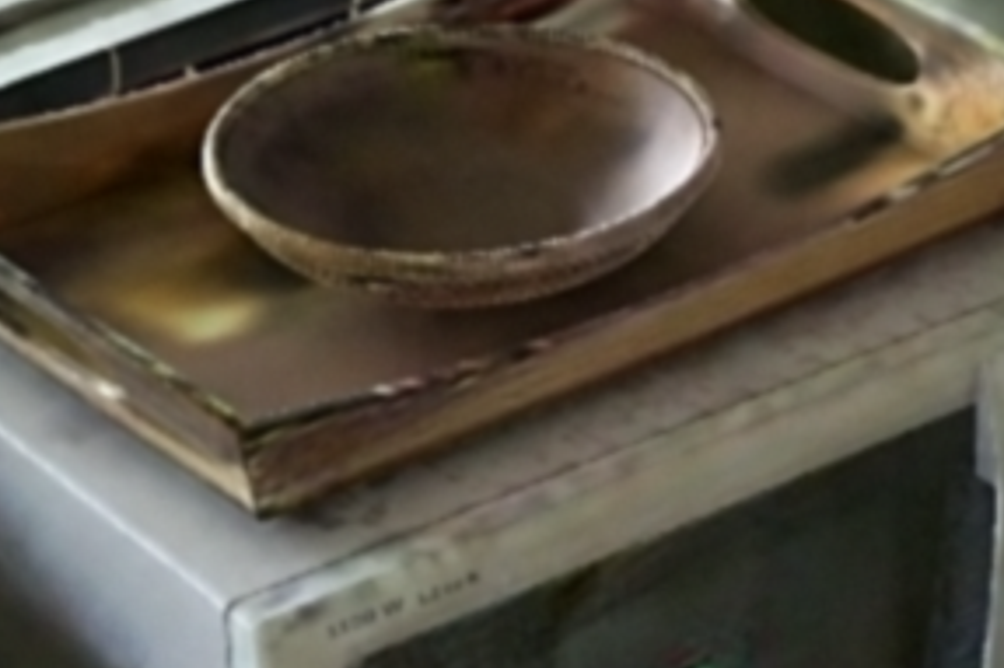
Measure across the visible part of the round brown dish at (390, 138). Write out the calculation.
Physical size: about 24.6 cm
Edge pixels: (203, 166), (716, 166)
Size in pixels = 716 - 203 = 513 px
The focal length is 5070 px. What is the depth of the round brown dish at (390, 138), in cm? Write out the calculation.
Distance from the camera = focal length * physical size / size in pixels = 5070 * 24.6 / 513 = 243.1 cm
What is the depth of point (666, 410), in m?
2.336
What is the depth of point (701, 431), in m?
2.319
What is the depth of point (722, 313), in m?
2.376
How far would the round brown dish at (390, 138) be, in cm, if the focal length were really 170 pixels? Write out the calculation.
Distance from the camera = focal length * physical size / size in pixels = 170 * 24.6 / 513 = 8.2 cm
